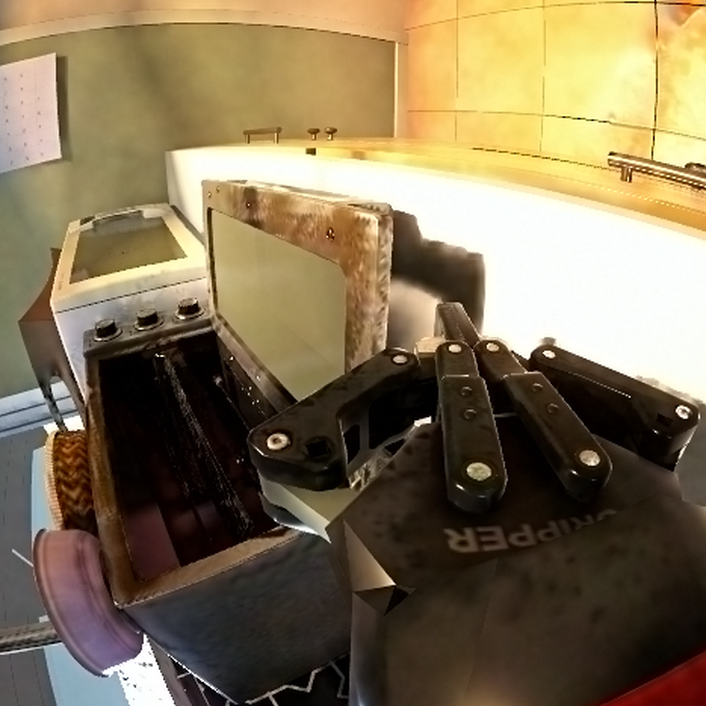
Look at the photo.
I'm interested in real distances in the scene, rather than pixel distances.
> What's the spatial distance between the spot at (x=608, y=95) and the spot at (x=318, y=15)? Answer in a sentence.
It's about 0.970 m.
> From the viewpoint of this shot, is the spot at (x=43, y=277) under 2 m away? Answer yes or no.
yes
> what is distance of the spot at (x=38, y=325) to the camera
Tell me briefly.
Depth: 0.501 m.
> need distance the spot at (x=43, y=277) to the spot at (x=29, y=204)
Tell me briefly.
0.218 m or so.
